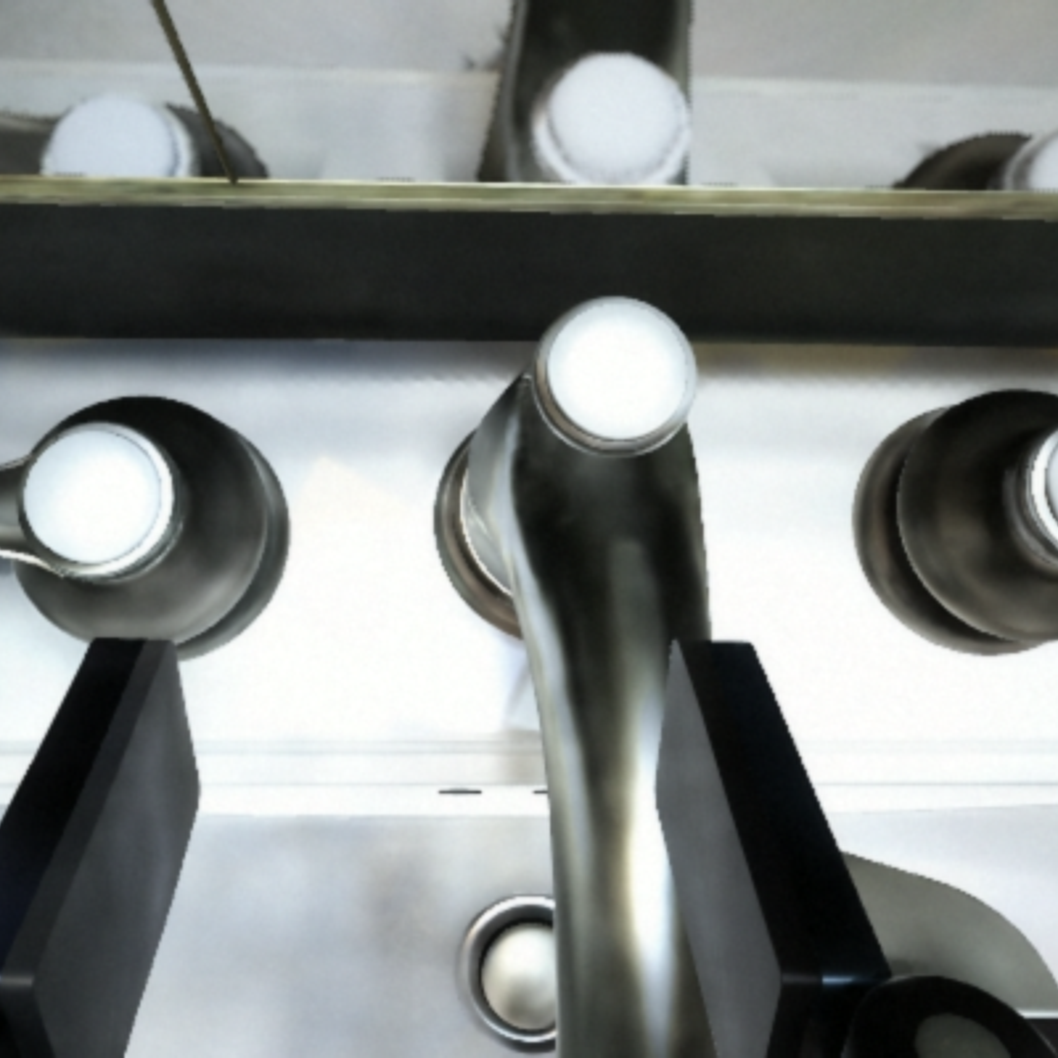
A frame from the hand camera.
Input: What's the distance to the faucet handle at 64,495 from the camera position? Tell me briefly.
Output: 20.0 cm from the camera.
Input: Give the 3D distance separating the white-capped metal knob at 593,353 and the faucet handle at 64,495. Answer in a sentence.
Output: They're about 10.7 cm apart.
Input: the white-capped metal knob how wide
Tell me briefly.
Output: The white-capped metal knob: about 2.7 cm.
